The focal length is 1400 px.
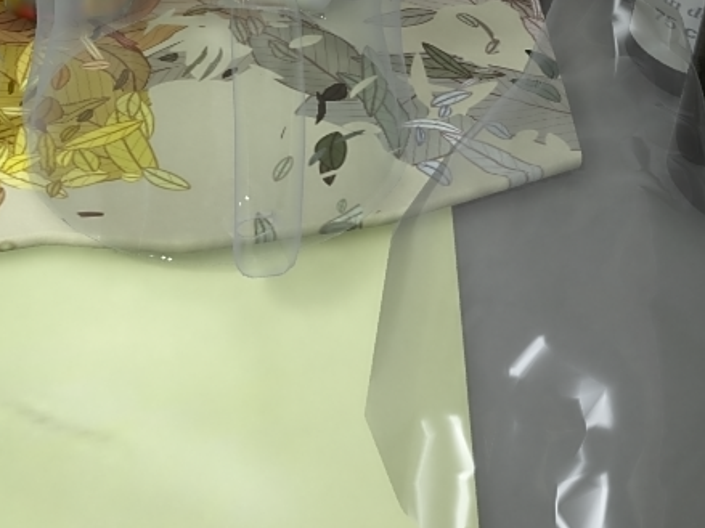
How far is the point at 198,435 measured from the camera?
42.7 centimetres

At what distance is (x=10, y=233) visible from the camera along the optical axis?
484 mm

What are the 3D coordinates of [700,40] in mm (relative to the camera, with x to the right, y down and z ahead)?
(123, -79, 495)

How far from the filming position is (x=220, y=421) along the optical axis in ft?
1.416

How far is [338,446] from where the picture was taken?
42.6cm

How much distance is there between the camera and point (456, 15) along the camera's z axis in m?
0.604

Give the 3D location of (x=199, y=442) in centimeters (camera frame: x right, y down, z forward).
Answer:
(-4.7, 5.4, 42.5)

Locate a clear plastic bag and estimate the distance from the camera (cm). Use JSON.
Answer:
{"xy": [585, 350], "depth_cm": 40.6}

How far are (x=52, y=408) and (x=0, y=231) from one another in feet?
0.269

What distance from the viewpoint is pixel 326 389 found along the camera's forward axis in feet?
1.457

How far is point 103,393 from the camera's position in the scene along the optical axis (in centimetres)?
43.8

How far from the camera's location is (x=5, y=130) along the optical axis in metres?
0.528

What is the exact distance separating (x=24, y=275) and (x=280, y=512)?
0.439 feet
